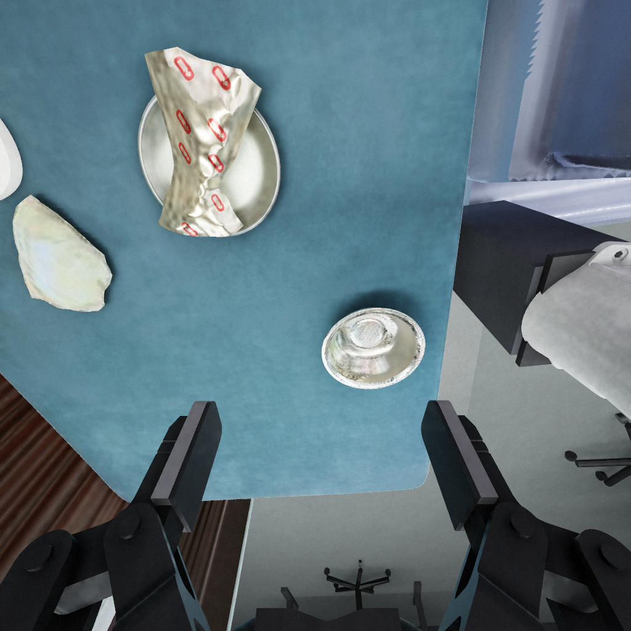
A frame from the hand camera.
please estimate depth for the beige crumpled packet at (70, 278)
Reply in plain English.
Judging by eye, the beige crumpled packet at (70, 278) is 32.2 cm from the camera.
I need to know: is the silver metal bowl at (388, 341) over 90 cm from the camera? Reply YES or NO.
NO
Quick one: depth of the surface at (193, 591)? Reply in plain English.
In camera coordinates, the surface at (193, 591) has a depth of 7.9 cm.
What's the distance from my viewpoint to the surface at (399, 416)? Reply in plain English.
The depth of the surface at (399, 416) is 49.3 cm.
how about the surface at (447, 455), is it farther than 4 cm from the camera
Reply YES or NO.
YES
